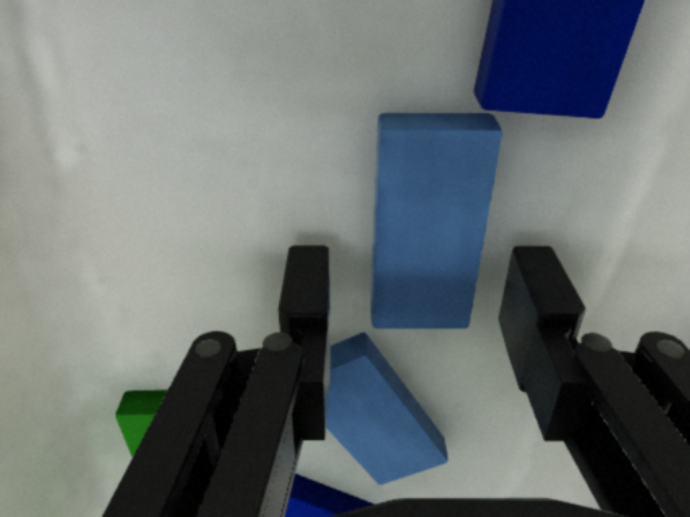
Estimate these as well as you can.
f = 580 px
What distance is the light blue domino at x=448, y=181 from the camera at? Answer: ~9.6 cm
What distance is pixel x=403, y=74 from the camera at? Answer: ~9.4 cm
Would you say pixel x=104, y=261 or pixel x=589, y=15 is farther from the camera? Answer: pixel x=104, y=261
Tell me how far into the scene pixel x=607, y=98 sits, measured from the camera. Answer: ~8.8 cm
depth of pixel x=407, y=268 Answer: ~10.6 cm
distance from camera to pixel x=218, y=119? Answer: ~9.8 cm
